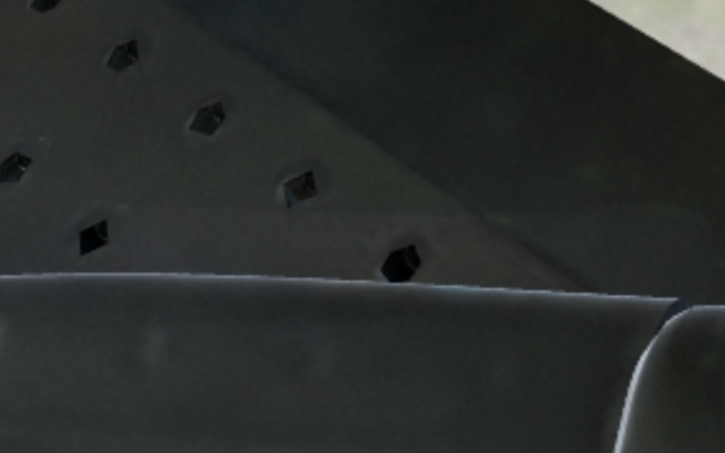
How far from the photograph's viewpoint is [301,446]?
0.28 metres

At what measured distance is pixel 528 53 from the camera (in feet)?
1.23

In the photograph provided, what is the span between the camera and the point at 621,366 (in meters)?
0.27

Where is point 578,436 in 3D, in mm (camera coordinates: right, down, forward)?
(23, 22, 263)

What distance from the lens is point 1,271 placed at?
0.38 meters

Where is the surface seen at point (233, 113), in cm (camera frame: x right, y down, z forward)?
(-2.0, -1.7, 37.7)

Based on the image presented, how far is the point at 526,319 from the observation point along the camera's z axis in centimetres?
27.7

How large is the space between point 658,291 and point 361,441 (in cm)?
7.7

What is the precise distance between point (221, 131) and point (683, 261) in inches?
3.09

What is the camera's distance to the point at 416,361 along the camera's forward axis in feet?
0.91

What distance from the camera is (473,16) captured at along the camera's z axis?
1.260ft

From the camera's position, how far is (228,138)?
1.229ft

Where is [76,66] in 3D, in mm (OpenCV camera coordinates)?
(-46, -26, 401)

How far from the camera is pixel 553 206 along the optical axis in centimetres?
35.4
